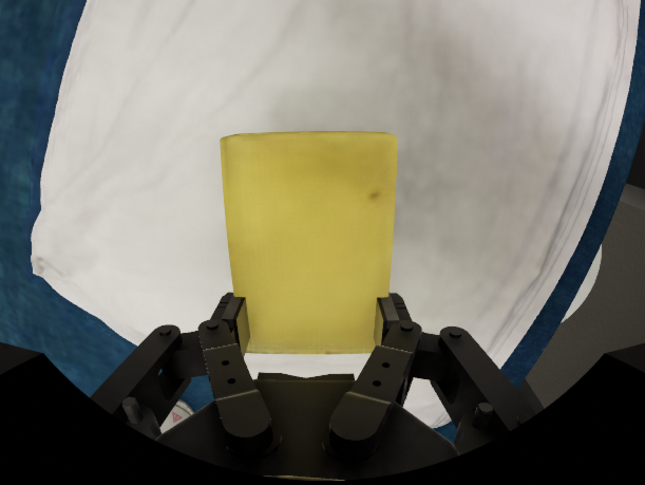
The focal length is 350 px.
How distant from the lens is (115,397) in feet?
0.286

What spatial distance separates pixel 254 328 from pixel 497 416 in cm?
11.3

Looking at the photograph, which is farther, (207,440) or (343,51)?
(343,51)

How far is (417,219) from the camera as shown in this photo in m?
0.210

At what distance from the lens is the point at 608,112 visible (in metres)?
0.183

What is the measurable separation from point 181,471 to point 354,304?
0.470 feet

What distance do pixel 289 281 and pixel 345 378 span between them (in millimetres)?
57

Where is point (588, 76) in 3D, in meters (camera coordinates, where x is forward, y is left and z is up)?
(0.173, -0.183, 0.114)

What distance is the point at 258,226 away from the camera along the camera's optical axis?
14.2cm

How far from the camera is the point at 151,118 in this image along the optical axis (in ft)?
0.622

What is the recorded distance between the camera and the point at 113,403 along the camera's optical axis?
85mm

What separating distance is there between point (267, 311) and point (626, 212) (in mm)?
1378

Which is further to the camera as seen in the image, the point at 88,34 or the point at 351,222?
the point at 88,34

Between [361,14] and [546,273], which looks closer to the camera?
[361,14]

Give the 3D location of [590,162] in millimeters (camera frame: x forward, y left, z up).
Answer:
(196, -193, 57)

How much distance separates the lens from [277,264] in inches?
5.83

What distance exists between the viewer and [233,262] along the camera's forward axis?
0.485ft
